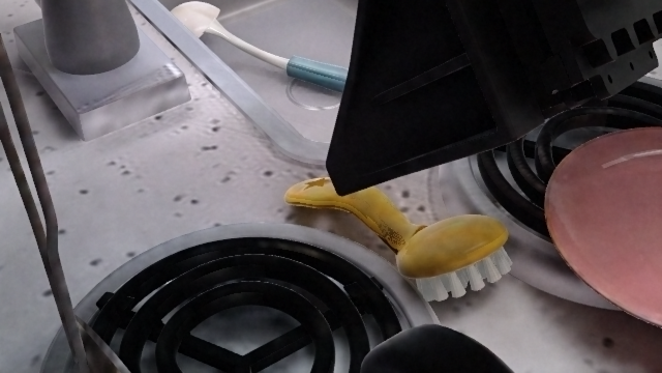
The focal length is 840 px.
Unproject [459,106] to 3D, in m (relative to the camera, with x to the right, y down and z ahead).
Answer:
(0.036, -0.023, 0.235)

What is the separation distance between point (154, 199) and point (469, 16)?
178mm

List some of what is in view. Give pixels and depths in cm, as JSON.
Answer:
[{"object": "yellow dish brush", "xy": [454, 255], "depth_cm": 27.3}]

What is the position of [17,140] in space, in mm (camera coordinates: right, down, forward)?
(-141, -21, 375)

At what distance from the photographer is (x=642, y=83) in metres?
0.36

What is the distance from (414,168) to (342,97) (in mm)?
34

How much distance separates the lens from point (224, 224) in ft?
1.09

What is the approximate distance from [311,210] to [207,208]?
42mm

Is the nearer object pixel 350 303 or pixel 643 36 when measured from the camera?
pixel 643 36

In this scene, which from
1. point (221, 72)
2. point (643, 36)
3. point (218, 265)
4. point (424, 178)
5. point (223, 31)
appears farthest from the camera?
point (223, 31)

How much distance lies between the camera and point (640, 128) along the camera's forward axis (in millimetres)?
317

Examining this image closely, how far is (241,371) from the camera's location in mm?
264

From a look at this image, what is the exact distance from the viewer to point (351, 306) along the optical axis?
0.900ft

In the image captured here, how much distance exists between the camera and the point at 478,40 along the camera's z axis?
0.685 ft

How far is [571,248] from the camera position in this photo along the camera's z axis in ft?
0.91

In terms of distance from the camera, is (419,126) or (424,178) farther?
(424,178)

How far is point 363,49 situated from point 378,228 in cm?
8.0

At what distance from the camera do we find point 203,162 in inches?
14.16
